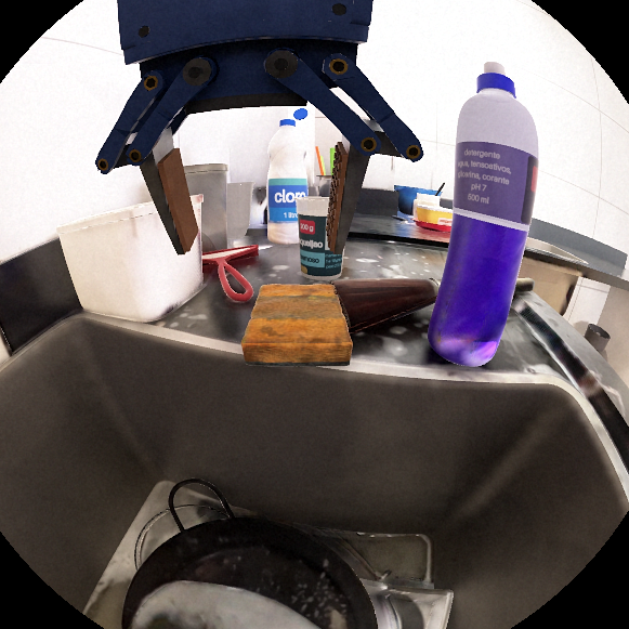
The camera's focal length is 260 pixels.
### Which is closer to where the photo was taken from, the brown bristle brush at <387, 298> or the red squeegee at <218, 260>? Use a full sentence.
Between the brown bristle brush at <387, 298> and the red squeegee at <218, 260>, the lens is nearest to the brown bristle brush.

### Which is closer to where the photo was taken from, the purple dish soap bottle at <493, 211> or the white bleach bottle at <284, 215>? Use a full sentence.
Between the purple dish soap bottle at <493, 211> and the white bleach bottle at <284, 215>, the lens is nearest to the purple dish soap bottle.

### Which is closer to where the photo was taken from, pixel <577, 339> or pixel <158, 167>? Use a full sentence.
Between pixel <577, 339> and pixel <158, 167>, the lens is nearest to pixel <158, 167>.

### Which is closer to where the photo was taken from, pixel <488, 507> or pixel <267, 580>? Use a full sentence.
Between pixel <488, 507> and pixel <267, 580>, the lens is nearest to pixel <488, 507>.

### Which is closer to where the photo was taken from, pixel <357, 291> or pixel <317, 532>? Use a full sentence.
Between pixel <357, 291> and pixel <317, 532>, the lens is nearest to pixel <357, 291>.

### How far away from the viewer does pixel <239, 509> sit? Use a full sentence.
Pixel <239, 509> is at a depth of 339 mm.

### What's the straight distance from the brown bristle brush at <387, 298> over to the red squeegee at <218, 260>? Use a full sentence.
The brown bristle brush at <387, 298> and the red squeegee at <218, 260> sit about 239 mm from each other.

